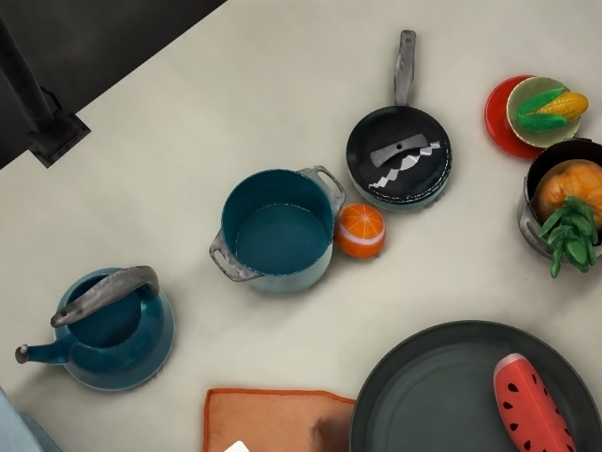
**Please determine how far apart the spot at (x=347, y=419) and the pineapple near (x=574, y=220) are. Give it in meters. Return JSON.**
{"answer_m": 0.30}

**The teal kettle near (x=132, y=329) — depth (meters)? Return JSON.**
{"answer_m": 1.19}

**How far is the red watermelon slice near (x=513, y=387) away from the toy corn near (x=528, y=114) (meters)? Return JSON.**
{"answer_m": 0.30}

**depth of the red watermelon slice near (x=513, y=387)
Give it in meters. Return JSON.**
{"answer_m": 1.10}

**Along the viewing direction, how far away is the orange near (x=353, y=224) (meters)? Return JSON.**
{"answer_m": 1.17}

